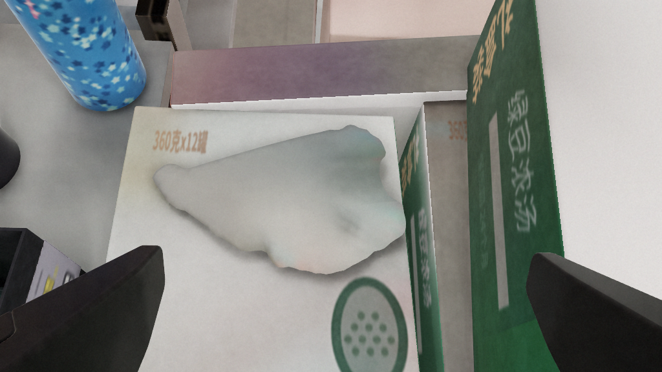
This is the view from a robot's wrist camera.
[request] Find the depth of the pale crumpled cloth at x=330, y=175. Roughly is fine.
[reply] approximately 32 cm
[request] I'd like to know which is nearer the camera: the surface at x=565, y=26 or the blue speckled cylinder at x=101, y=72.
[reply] the surface at x=565, y=26
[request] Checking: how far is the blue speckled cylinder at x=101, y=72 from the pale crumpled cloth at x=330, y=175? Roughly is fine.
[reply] approximately 20 cm
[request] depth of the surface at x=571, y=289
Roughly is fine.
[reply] approximately 10 cm
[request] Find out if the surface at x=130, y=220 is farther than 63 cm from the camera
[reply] no
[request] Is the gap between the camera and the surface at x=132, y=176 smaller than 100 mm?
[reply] no
